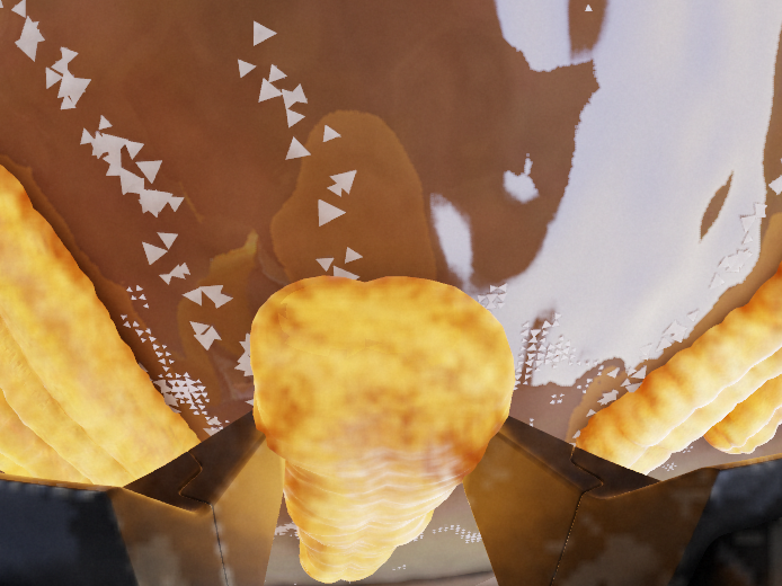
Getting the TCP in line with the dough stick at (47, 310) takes 8.0cm left and 2.7cm up.
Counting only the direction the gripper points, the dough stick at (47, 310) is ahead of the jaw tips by 0.8cm.
